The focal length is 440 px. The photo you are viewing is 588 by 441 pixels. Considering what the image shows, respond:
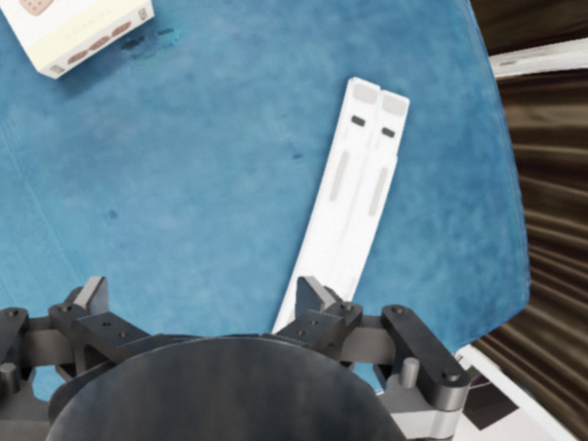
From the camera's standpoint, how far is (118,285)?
14.15 inches

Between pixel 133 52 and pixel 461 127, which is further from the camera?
pixel 461 127

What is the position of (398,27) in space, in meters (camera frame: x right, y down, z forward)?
(0.105, -0.176, 0.381)

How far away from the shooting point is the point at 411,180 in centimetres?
41.1

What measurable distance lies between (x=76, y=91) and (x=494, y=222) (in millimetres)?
428

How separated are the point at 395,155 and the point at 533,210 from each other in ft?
1.574

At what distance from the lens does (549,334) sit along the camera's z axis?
80.0 cm

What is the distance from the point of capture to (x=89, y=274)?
0.351m

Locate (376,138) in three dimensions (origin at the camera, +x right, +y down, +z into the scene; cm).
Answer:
(7.3, -7.0, 37.7)

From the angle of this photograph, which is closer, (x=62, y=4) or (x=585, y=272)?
(x=62, y=4)

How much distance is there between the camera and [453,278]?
44.5cm

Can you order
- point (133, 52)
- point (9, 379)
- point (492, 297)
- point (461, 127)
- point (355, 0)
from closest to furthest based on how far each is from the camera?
point (9, 379), point (133, 52), point (355, 0), point (461, 127), point (492, 297)

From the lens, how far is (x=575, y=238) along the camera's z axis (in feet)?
2.066

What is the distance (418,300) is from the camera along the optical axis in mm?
439

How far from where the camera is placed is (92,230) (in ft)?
1.131

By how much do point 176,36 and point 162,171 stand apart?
0.114 meters

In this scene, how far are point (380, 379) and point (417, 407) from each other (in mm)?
42
